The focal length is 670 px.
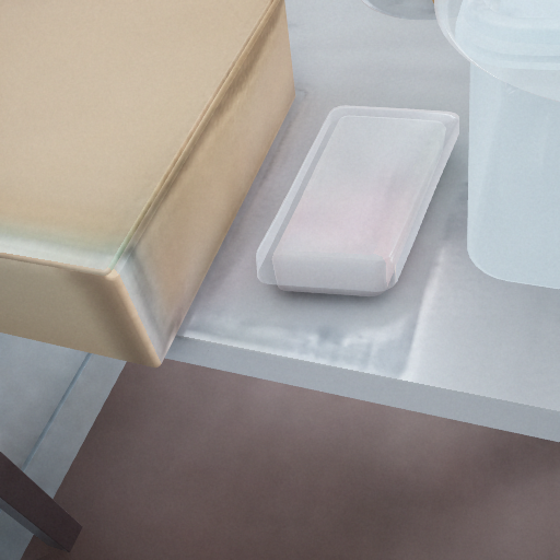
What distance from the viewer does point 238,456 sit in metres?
1.022

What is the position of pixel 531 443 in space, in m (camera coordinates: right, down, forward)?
(0.364, 0.237, 0.965)

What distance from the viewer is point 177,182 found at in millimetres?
224

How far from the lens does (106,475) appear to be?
1.036 meters

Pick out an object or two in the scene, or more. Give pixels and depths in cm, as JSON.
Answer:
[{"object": "small flat pack", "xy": [331, 237], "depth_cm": 23.6}]

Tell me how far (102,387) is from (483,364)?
3.187 feet

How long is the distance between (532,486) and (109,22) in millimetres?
862

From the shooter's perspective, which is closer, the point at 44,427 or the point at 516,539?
the point at 516,539

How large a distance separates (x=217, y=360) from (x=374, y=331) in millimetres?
60

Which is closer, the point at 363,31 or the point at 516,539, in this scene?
the point at 363,31

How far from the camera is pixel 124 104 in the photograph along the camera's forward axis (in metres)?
0.250

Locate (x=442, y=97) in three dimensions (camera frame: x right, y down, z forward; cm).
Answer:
(7.6, -8.5, 31.0)

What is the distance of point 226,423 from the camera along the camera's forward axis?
106.1 centimetres

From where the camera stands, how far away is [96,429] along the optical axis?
1.091m

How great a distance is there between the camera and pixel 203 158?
0.240 metres

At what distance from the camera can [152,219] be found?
0.696 feet

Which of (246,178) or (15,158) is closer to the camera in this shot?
(15,158)

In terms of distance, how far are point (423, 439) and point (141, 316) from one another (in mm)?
849
